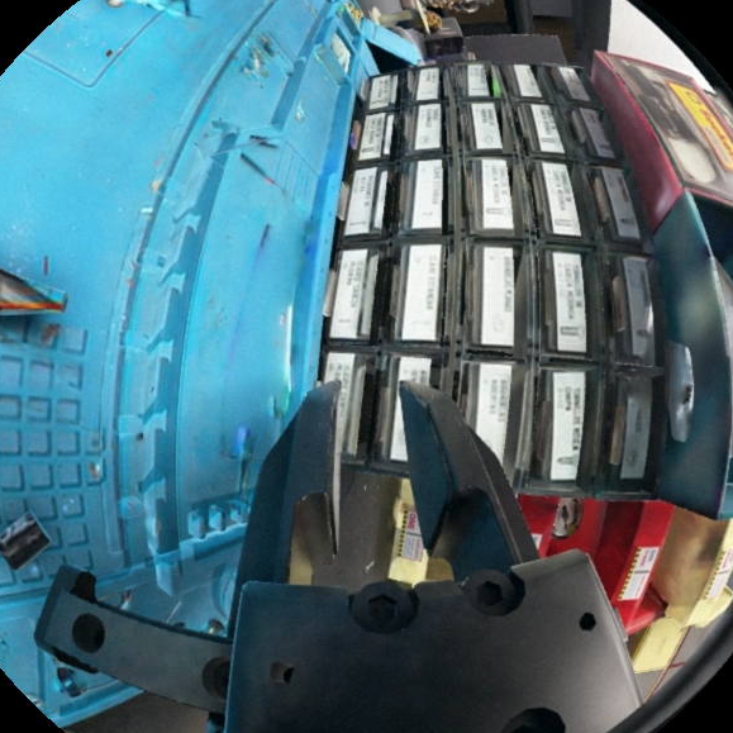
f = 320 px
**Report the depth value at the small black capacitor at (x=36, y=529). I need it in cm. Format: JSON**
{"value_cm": 3.4}

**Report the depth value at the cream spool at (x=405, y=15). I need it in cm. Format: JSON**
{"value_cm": 19.7}

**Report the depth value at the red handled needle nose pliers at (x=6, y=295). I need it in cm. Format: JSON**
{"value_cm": 3.1}

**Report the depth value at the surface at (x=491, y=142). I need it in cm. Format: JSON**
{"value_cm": 13.3}

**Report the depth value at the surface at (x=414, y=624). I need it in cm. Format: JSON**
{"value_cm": 2.0}

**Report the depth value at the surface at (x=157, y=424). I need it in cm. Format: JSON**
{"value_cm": 7.2}

